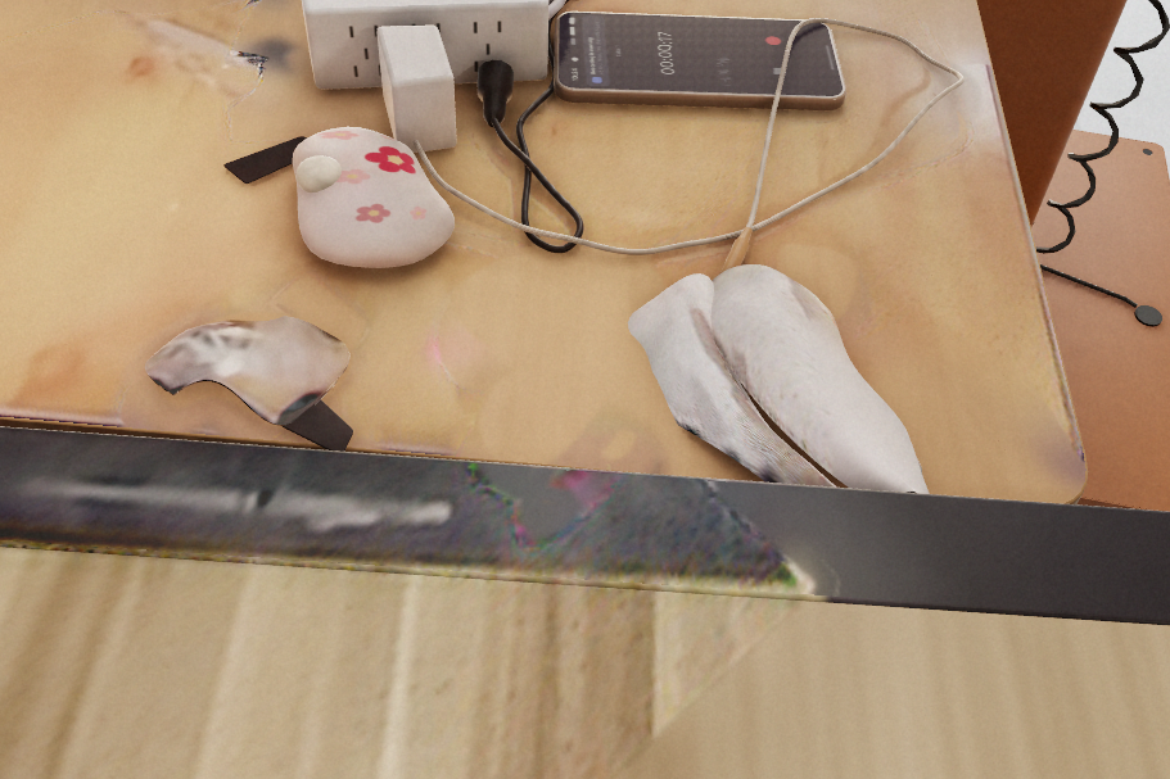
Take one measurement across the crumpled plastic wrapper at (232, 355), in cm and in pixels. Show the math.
True span ~ 7.4 cm
Opposite edges: (174, 338), (333, 385)
Span in pixels = sqrt((333 - 174)**2 + (385 - 338)**2) = 166 px
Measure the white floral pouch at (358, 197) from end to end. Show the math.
True span ~ 6.5 cm
Opposite edges: (297, 204), (435, 190)
Span in pixels = sqrt((435 - 297)**2 + (204 - 190)**2) = 139 px
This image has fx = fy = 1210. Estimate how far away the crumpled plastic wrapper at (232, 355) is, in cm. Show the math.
Depth = focal length * true span / span in pixels = 1210 * 7.4 / 166 = 53.9 cm
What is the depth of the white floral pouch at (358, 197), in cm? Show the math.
Depth = focal length * true span / span in pixels = 1210 * 6.5 / 139 = 56.6 cm
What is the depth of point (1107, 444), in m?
1.157
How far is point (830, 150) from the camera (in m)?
0.666
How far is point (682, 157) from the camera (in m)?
0.654
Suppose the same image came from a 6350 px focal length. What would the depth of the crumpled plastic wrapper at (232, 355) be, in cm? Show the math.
Depth = focal length * true span / span in pixels = 6350 * 7.4 / 166 = 283.1 cm
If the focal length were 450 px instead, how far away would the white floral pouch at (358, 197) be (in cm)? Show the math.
Depth = focal length * true span / span in pixels = 450 * 6.5 / 139 = 21.0 cm
